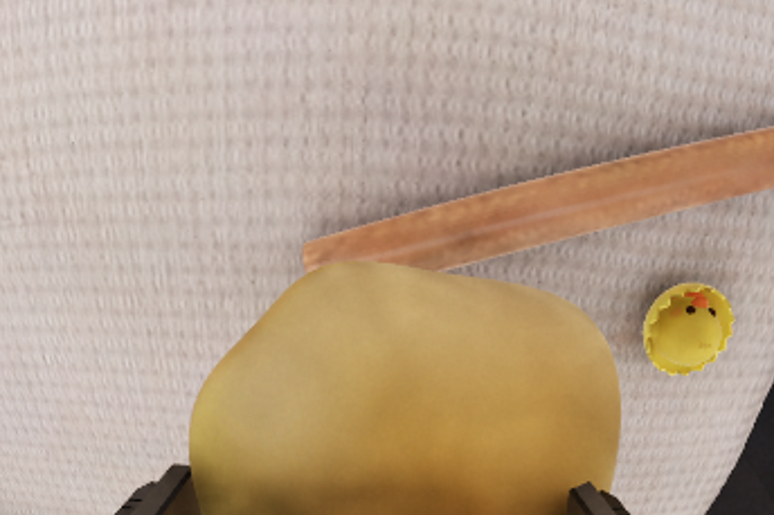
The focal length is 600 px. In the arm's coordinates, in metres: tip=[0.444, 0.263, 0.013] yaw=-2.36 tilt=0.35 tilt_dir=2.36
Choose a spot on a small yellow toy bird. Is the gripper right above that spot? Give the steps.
Small yellow toy bird: at (689, 345)
Where the gripper would land: (377, 406)
Gap right in the picture ≈ 0.137 m
Gap up in the picture ≈ -0.014 m (measured in the arm's xy plane; from this camera angle, the point appears above the landing spot)
Picture right, in the arm's axes = (cos(yaw), sin(yaw)) = (cos(-2.36), sin(-2.36)) = (-0.710, -0.704)
Picture up, in the arm's axes = (-sin(yaw), cos(yaw)) = (0.704, -0.710)
Move = gap right · picture right + gap up · picture up = 0.137 · (-0.710, -0.704) + (-0.014) · (0.704, -0.710) = (-0.107, -0.087) m
Target = tip + move = (0.444, 0.263) + (-0.107, -0.087) = (0.337, 0.176) m
Distance to move = √((-0.107)² + (-0.087)²) = 0.138 m
Lined up (within 0.02 m)? 0.138 ≥ 0.02, so no
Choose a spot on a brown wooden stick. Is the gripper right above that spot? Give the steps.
Brown wooden stick: at (493, 212)
Where the gripper would land: (377, 406)
Gap right in the picture ≈ 0.044 m
Gap up in the picture ≈ 0.038 m
Picture right, in the arm's axes = (cos(yaw), sin(yaw)) = (cos(-2.36), sin(-2.36)) = (-0.710, -0.704)
Picture up, in the arm's axes = (-sin(yaw), cos(yaw)) = (0.704, -0.710)
Move = gap right · picture right + gap up · picture up = 0.044 · (-0.710, -0.704) + 0.038 · (0.704, -0.710) = (-0.004, -0.058) m
Target = tip + move = (0.444, 0.263) + (-0.004, -0.058) = (0.440, 0.205) m
Distance to move = √((-0.004)² + (-0.058)²) = 0.058 m
Lined up (within 0.02 m)? 0.058 ≥ 0.02, so no
